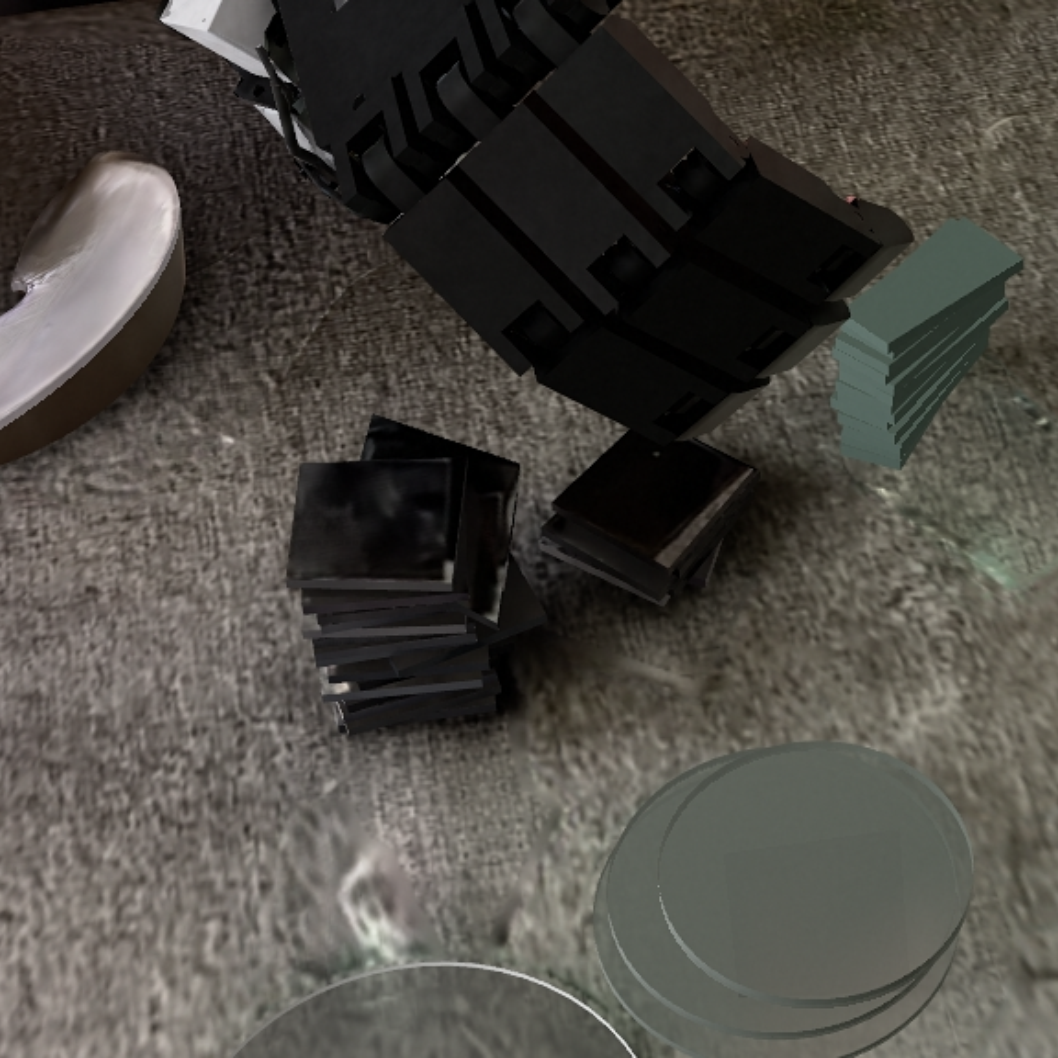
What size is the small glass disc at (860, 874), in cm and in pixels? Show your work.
Actual size ≈ 9.9 cm
Endpoints: (657, 874), (973, 874)
Size in the image = 973 - 657 = 316 px
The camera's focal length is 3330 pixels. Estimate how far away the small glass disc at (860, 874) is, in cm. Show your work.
Depth = focal length * actual size / size in the image = 3330 * 9.9 / 316 = 104.3 cm
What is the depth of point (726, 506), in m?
1.140
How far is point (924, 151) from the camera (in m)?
1.292
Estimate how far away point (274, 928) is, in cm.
105.5
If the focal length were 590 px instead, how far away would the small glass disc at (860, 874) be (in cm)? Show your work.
Depth = focal length * actual size / size in the image = 590 * 9.9 / 316 = 18.5 cm
